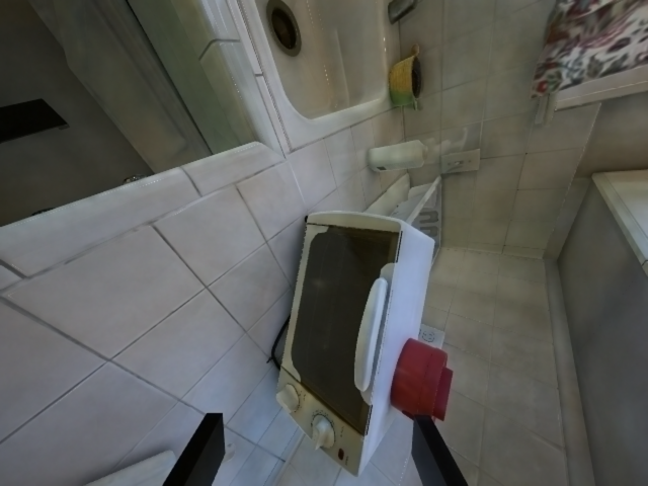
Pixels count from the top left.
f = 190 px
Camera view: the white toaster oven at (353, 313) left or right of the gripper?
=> Right
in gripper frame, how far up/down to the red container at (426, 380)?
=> 14.4 centimetres down
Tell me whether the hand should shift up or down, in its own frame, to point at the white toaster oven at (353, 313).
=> Down
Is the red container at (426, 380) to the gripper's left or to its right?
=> Right
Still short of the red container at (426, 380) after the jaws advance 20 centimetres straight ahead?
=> Nope
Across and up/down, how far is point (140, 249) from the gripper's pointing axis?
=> 20.1 centimetres left, then 6.2 centimetres up
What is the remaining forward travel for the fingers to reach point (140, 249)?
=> 12.1 centimetres
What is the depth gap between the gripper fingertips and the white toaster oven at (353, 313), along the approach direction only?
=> 18.0 centimetres
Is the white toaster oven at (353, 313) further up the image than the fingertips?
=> Yep
